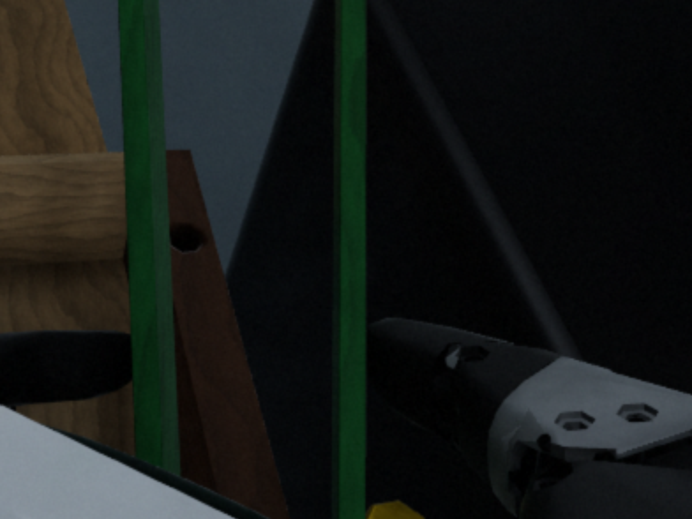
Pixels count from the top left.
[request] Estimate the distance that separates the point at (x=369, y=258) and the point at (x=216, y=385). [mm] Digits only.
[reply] 110
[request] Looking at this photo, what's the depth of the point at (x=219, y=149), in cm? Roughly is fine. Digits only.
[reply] 132
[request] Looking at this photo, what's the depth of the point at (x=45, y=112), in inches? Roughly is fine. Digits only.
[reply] 12
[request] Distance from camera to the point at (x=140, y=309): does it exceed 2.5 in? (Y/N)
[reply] Y
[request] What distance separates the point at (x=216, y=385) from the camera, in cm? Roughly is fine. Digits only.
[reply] 21
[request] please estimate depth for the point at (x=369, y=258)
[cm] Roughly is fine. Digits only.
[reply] 31
